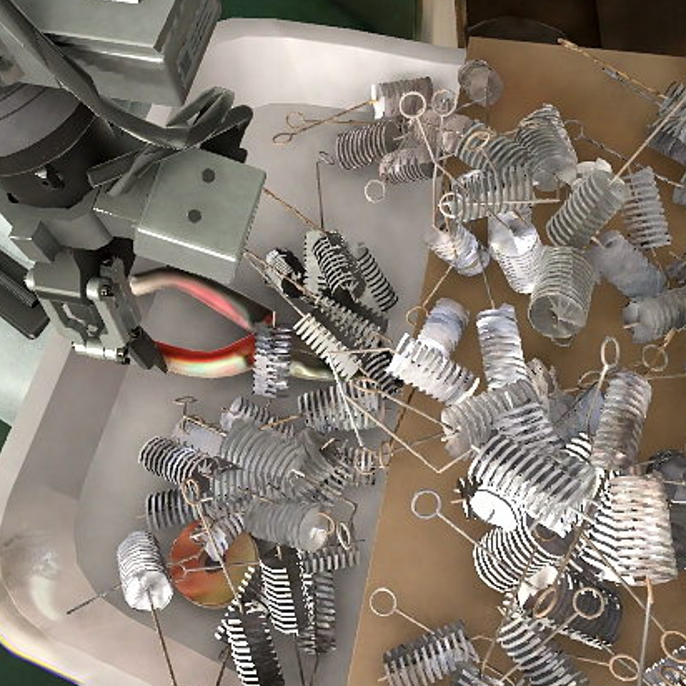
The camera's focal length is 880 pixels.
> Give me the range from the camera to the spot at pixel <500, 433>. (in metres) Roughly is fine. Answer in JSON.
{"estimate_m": 0.33}
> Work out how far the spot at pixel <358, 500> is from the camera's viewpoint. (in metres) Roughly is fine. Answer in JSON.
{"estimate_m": 0.47}
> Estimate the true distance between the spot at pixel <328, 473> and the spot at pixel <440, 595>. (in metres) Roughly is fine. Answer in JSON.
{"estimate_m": 0.08}
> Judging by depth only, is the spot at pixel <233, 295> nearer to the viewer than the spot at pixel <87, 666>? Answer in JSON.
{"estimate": false}
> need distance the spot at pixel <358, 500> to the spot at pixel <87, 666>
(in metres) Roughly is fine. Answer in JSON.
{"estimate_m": 0.16}
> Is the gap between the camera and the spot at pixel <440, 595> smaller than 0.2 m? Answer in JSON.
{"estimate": false}
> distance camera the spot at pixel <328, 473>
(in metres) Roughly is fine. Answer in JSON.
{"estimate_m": 0.44}
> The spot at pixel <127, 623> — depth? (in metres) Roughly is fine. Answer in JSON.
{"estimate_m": 0.44}
